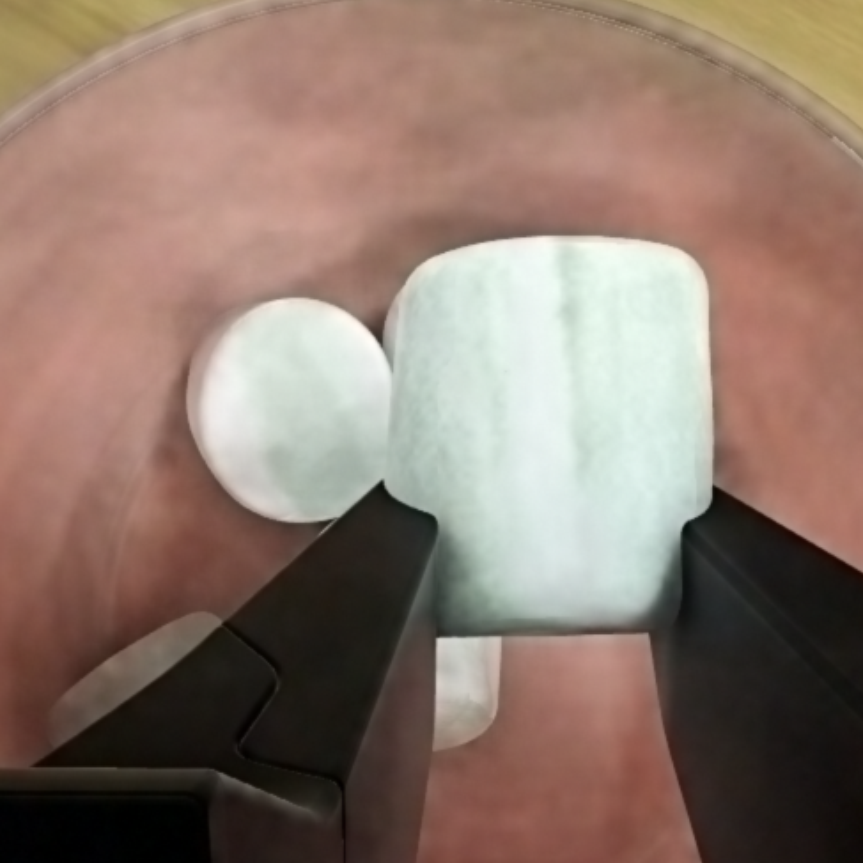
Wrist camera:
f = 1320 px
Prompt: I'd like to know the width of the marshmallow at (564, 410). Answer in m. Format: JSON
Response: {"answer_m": 0.025}

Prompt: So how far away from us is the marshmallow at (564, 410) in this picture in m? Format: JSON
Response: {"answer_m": 0.096}

